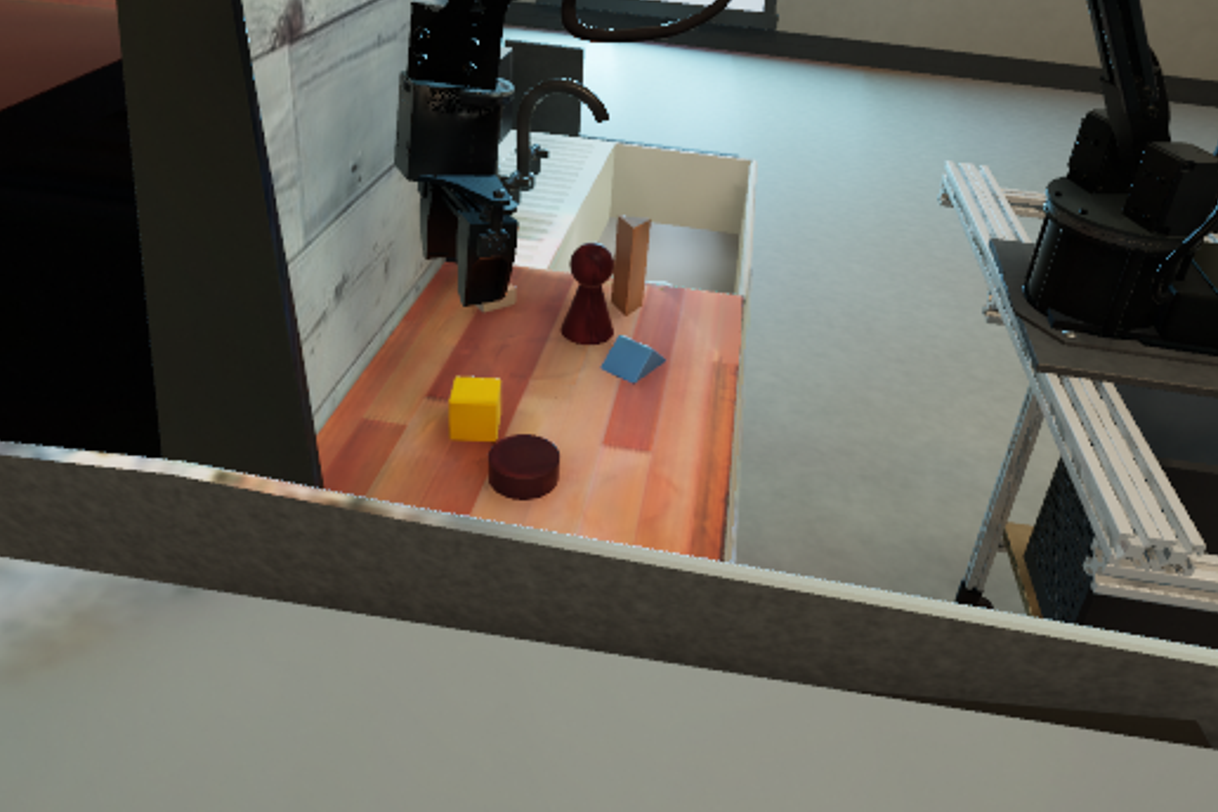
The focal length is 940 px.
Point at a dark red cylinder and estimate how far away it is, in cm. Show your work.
Position in the image: (532, 470)
Opposite edges: (488, 467), (558, 467)
Size in the image = 558 - 488 = 70 px
Actual size ≈ 3.9 cm
Depth = focal length · actual size / size in the image = 940 · 3.9 / 70 = 52.4 cm
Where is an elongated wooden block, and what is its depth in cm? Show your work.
Position in the image: (624, 286)
Opposite edges: (624, 315), (634, 217)
Size in the image = √((634 - 624)² + (315 - 217)²) = 99 px
Actual size ≈ 7.8 cm
Depth = focal length · actual size / size in the image = 940 · 7.8 / 99 = 74.1 cm
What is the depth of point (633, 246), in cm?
68.9
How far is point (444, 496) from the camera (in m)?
0.521
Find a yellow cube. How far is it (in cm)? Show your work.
Position in the image: (473, 409)
Opposite edges: (474, 377), (474, 441)
Size in the image = 441 - 377 = 64 px
Actual size ≈ 3.8 cm
Depth = focal length · actual size / size in the image = 940 · 3.8 / 64 = 55.8 cm
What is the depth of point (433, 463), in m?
0.545
